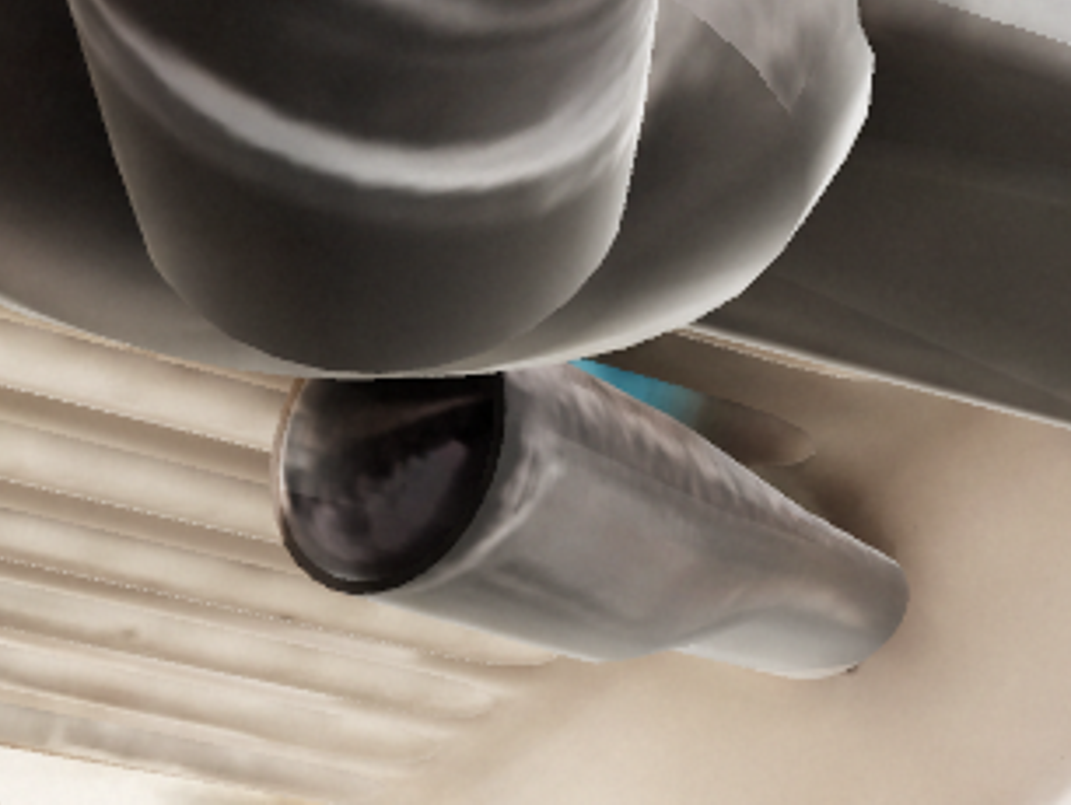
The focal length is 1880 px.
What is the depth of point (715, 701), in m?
0.302
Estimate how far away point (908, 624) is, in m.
0.266
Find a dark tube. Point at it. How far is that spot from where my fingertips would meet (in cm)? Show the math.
Where the fingertips would meet: pixel (362, 406), depth: about 8.5 cm
Dark tube: pixel (491, 505), depth: about 19.6 cm
Forward = object depth - fingertip depth = 19.6 - 8.5 = 11.1 cm
Right of the fingertips: about 1.1 cm
Down from the fingertips: about 2.4 cm
Straight-line distance = sqrt(forward^2 + right^2 + down^2) = sqrt(11.1^2 + 1.1^2 + 2.4^2) = 11.4 cm
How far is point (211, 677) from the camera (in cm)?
33.1
